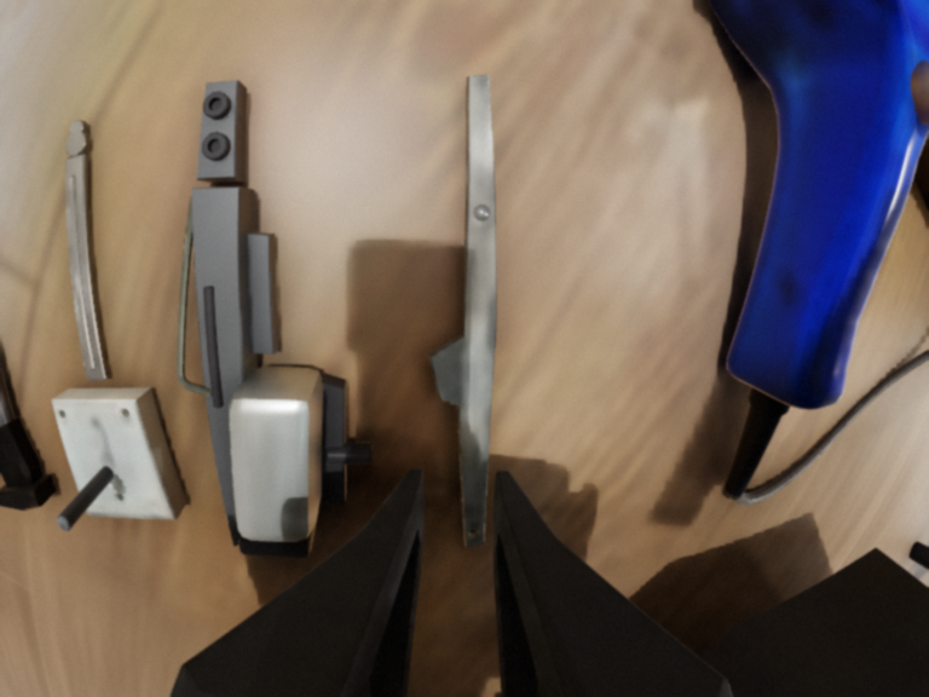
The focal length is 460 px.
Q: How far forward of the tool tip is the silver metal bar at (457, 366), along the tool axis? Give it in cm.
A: 1.1 cm
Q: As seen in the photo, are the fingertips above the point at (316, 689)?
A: yes
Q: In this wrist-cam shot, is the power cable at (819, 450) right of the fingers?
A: yes
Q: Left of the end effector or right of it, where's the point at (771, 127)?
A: right
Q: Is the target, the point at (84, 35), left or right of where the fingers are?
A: left
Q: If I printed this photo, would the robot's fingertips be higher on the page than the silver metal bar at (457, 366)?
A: no
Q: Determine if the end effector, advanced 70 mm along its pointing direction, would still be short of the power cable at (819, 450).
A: no
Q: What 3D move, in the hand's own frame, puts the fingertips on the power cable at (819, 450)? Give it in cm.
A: right: 14.7 cm, down: 2.3 cm, forward: 2.9 cm
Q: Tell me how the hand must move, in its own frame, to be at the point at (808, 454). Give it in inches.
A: right: 5.6 in, down: 1.0 in, forward: 1.2 in
